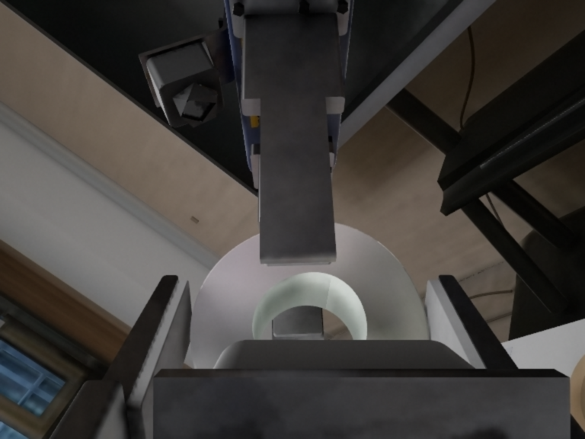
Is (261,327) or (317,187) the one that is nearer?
(317,187)

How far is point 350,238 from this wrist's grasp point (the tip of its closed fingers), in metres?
0.024

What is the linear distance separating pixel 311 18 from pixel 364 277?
0.082 metres

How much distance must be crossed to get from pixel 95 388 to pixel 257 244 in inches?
2.69

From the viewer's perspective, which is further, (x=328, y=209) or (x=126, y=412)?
(x=328, y=209)

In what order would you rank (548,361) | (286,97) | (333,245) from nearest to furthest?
(333,245), (286,97), (548,361)

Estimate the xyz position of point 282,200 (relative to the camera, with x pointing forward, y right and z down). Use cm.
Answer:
(12.8, -0.3, -0.5)

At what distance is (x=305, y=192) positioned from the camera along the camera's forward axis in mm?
129

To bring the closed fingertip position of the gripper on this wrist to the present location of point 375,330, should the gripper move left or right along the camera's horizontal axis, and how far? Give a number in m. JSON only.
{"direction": "right", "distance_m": 0.018}

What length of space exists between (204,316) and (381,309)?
0.049 m

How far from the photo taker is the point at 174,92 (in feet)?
0.617

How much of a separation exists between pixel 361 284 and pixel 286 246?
0.032 m

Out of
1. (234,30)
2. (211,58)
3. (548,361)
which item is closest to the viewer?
(234,30)

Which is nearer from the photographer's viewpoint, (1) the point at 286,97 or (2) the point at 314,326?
(1) the point at 286,97

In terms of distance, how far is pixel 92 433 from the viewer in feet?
0.270

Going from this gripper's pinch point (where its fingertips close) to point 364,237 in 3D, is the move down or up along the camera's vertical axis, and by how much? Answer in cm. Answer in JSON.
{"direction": "up", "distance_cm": 1.9}

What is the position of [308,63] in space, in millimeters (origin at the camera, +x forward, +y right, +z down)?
(149, 5, -46)

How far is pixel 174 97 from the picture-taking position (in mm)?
189

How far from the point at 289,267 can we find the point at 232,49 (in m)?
0.092

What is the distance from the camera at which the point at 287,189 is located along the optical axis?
130 millimetres

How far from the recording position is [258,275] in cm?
14.5

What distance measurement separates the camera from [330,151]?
22.2cm

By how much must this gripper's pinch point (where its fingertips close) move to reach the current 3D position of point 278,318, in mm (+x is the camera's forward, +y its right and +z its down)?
(37, -10, 11)

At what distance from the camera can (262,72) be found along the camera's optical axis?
148mm

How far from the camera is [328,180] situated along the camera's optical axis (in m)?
0.131

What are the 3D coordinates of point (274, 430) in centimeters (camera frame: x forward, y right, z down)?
(3.2, -0.1, 1.4)
